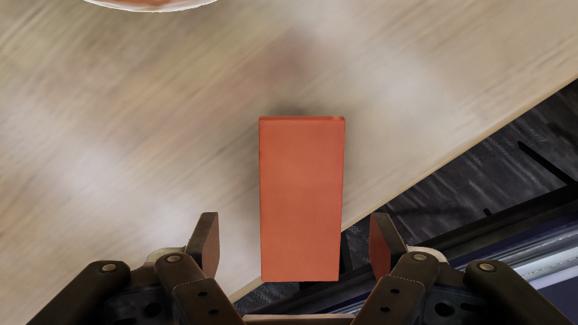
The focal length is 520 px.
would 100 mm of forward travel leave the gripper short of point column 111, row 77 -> No.
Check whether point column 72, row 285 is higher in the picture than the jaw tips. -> No.
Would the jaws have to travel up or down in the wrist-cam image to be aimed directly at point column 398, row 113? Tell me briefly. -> Up, as the camera sees it.
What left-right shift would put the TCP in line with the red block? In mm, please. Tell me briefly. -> About 3 mm left, I think.
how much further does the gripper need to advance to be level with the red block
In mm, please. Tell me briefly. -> 18 mm or so.
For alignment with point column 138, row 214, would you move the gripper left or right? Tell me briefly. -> Left for point column 138, row 214.
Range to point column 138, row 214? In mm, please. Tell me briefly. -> Estimated at 272 mm.
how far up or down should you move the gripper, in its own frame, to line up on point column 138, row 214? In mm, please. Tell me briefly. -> Move the gripper 18 mm down.
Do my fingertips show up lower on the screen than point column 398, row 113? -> Yes.
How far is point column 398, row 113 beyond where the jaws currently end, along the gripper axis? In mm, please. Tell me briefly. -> Around 55 mm to go.
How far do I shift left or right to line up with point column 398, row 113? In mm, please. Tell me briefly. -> 51 mm right, approximately.
